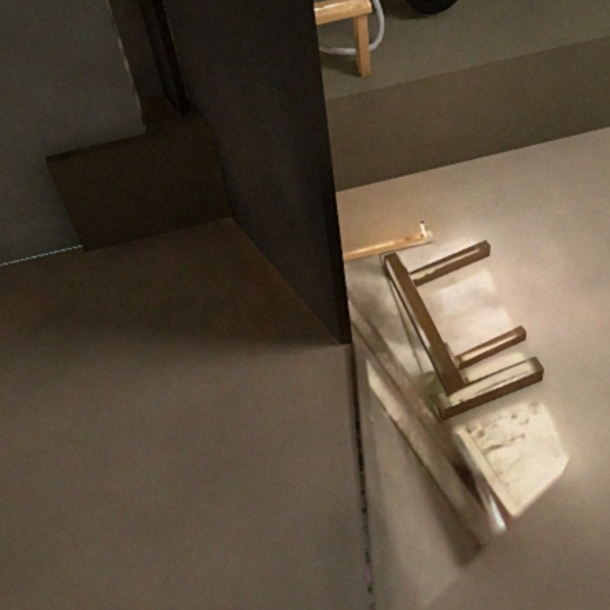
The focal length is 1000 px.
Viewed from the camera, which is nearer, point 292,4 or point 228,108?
point 292,4

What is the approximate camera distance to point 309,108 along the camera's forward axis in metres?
1.688

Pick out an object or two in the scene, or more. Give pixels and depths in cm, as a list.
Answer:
- dark door (262, 84): 182.7 cm

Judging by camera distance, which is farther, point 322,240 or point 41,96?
point 41,96

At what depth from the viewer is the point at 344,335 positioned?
2174mm

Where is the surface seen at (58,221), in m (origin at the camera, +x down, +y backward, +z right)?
(-0.195, -2.398, -0.580)

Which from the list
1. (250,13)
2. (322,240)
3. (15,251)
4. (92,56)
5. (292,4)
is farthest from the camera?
(15,251)

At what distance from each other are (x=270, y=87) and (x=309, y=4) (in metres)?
0.282

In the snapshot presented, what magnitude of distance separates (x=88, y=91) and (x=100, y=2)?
0.211 m

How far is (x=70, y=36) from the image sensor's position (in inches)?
80.38

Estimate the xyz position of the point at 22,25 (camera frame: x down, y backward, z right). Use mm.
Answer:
(-540, -2001, -546)

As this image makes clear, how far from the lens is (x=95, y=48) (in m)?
2.074

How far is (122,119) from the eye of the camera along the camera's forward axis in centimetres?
222.1

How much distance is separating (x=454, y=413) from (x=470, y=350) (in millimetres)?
154

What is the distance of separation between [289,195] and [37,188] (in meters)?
0.654

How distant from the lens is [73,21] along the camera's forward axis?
2018 mm

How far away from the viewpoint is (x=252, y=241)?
2.421 meters

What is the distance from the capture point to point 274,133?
74.76 inches
